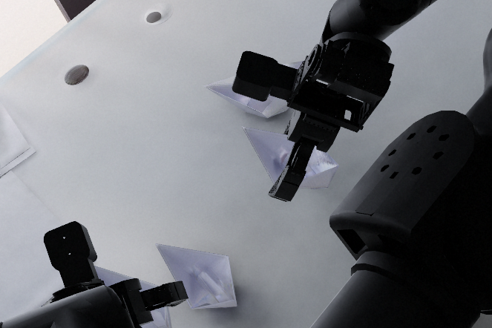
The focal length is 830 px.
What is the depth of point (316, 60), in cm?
97.3
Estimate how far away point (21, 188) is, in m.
1.476
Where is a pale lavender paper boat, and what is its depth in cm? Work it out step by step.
Pixel: (207, 287)
Opposite edges: (195, 250), (197, 308)
Apparent span = sqrt((197 - 195)^2 + (308 - 250)^2) = 58 px
Real span ≈ 8.5 cm
Distance from the camera = focal length * real span / apparent span = 830 * 8.5 / 58 = 121.6 cm
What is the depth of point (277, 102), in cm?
133.8
